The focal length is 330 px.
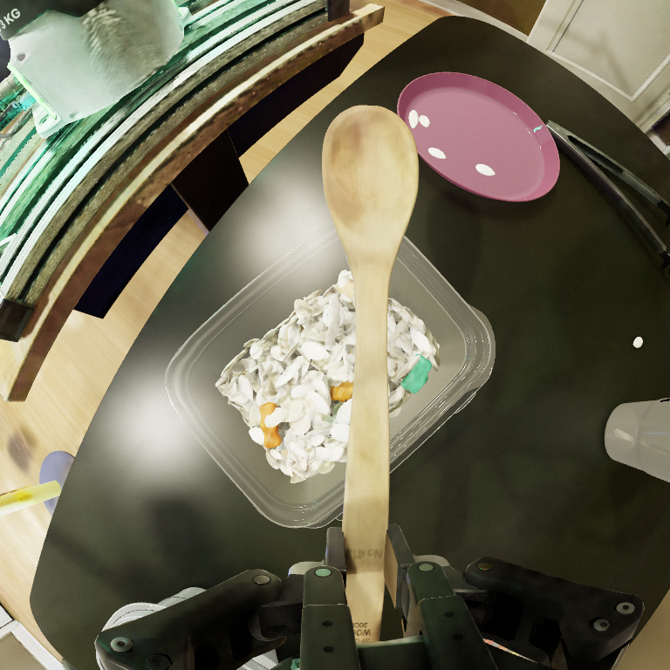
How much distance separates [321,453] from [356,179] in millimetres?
174

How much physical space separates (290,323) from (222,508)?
165 mm

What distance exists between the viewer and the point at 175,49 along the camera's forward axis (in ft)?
0.60

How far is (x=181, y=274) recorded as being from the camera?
0.27 m

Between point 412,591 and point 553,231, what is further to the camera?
point 553,231

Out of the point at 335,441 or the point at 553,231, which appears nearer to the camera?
the point at 335,441

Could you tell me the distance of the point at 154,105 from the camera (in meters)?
0.20

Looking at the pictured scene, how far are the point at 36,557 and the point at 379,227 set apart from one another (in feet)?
6.28

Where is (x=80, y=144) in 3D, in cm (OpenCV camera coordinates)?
(-24.7, -18.5, 21.8)

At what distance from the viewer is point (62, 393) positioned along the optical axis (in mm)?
960

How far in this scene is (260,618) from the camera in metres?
0.07

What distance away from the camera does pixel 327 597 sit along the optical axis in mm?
71

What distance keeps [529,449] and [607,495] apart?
5.29 inches

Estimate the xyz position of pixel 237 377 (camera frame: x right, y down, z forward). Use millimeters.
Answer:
(-69, 30, 229)

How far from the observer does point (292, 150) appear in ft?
0.94

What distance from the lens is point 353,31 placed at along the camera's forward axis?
277 mm

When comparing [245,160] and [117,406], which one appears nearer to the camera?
[117,406]
